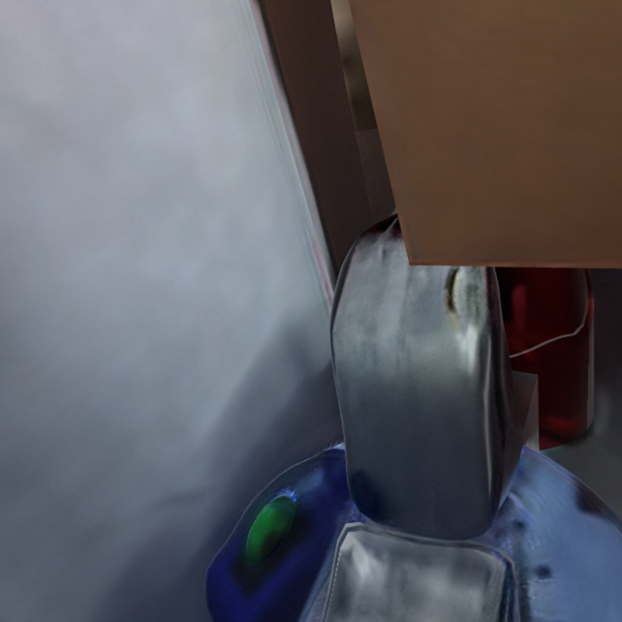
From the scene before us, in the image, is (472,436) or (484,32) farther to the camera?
(472,436)

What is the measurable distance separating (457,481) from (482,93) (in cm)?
23.3

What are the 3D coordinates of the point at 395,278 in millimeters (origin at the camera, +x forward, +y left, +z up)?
(392, -70, 27)

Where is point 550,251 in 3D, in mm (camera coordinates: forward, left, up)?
(172, -86, 21)

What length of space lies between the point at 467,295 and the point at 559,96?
220 mm

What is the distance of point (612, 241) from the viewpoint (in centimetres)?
16.1

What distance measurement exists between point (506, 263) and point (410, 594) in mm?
219

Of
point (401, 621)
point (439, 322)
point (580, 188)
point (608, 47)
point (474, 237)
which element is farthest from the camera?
point (439, 322)

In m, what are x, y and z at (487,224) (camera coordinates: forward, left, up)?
(0.176, -0.065, 0.032)

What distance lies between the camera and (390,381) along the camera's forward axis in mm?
344

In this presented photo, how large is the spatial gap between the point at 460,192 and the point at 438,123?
0.026 meters

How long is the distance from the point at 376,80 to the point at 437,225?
2.27 inches

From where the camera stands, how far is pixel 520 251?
0.581ft

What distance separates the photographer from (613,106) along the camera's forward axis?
5.35 inches

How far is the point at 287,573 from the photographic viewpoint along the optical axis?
0.337 metres

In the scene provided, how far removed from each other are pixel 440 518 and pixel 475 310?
0.458ft

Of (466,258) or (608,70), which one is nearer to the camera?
(608,70)

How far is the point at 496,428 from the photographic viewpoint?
30.5cm

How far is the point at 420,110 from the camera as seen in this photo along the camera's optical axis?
0.523 feet

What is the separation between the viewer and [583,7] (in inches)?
4.90

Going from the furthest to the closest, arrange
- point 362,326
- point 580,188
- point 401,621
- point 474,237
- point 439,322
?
point 362,326, point 439,322, point 401,621, point 474,237, point 580,188

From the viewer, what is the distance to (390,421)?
1.095ft

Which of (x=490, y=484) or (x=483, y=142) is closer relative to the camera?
(x=483, y=142)
